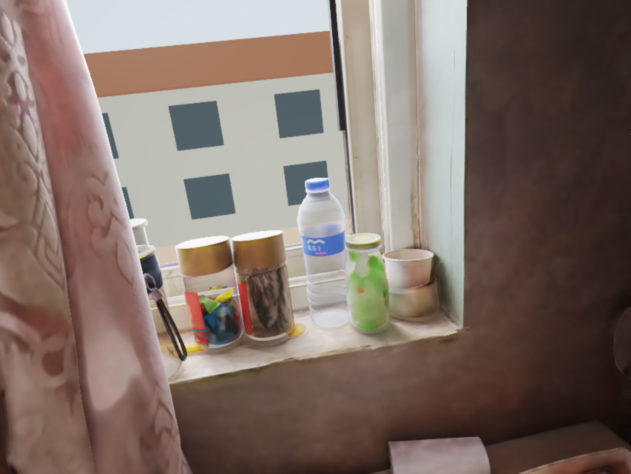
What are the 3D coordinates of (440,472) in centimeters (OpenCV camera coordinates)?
(16.3, 30.7, 48.9)

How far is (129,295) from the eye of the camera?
330 mm

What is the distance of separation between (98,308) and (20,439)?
4.30 inches

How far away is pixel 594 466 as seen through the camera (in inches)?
19.23

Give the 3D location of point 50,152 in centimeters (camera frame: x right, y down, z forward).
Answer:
(-20.0, -6.4, 27.4)

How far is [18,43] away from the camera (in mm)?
244

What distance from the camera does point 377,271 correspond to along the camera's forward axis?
503 millimetres

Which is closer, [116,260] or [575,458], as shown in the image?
[116,260]

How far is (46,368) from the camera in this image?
28.1cm

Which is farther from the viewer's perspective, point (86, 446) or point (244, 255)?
point (244, 255)

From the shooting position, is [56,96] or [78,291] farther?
[78,291]

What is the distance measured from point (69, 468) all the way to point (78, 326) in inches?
4.92

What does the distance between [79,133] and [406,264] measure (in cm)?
42.3

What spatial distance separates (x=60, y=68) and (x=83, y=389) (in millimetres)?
274

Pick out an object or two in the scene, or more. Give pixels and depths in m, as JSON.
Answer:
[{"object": "water bottle", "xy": [324, 248], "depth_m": 0.502}, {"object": "small jar", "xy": [367, 291], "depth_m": 0.504}]

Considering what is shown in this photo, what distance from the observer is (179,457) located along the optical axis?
0.395 m

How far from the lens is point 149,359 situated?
1.153 feet

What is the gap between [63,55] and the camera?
11.05 inches
